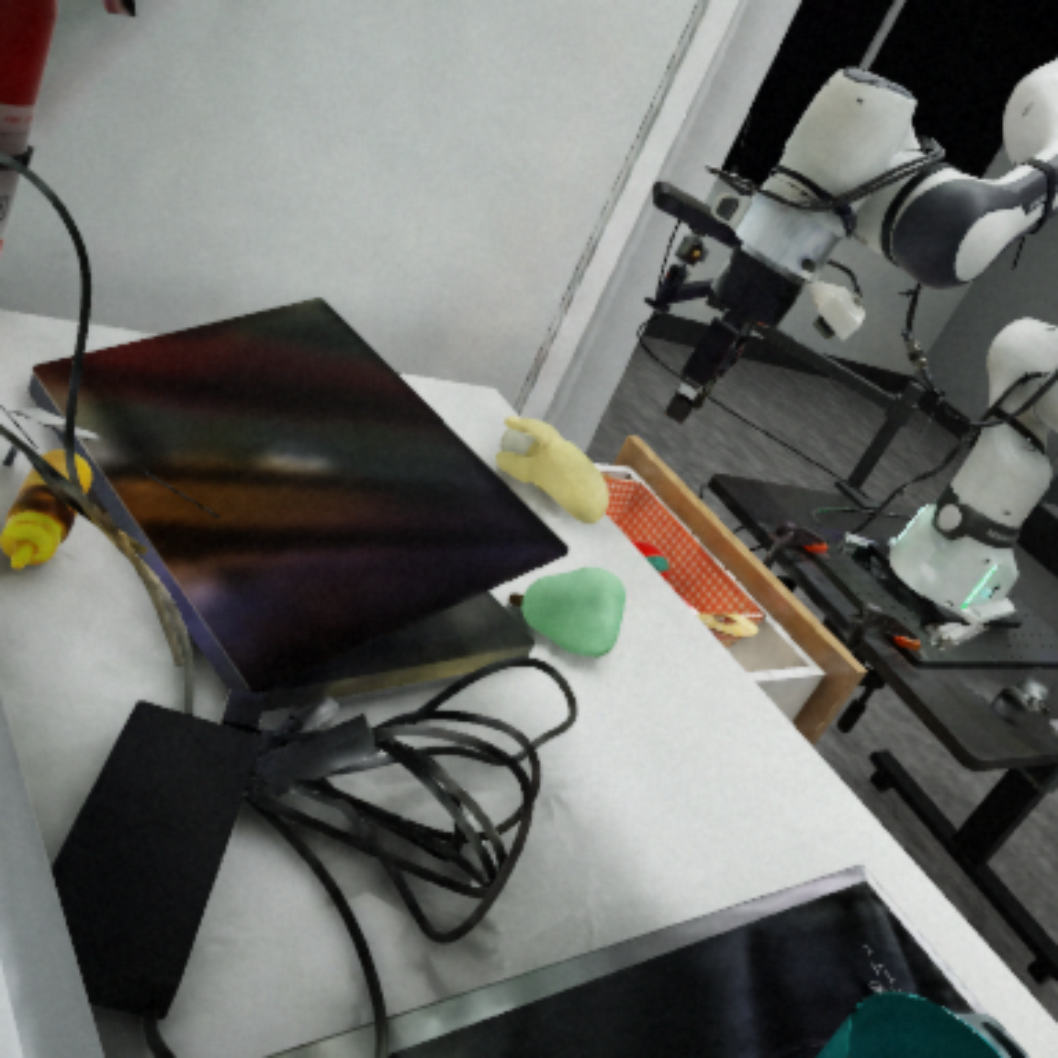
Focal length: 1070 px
What's the z-distance of the black power brick from the camera (centimetres)? Format: JSON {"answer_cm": 51.4}
How much is the width of the banana plush toy @ 527,450 (centimetres)? Format: JSON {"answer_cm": 5.2}
Between the green pear plush toy @ 552,610 and the banana plush toy @ 527,450, which is further from where the shot was taken? Format: JSON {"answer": "banana plush toy"}
Teleop here, how wide is the green pear plush toy @ 552,610 so I can set the jaws (centimetres)? Format: JSON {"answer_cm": 7.6}
Which has more distance from the camera: the yellow squeeze bottle @ 48,522 or the flat panel @ 571,312? Format: JSON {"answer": "flat panel"}
how long the banana plush toy @ 527,450 in real life
I need it in centimetres. Format: JSON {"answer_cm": 12.2}
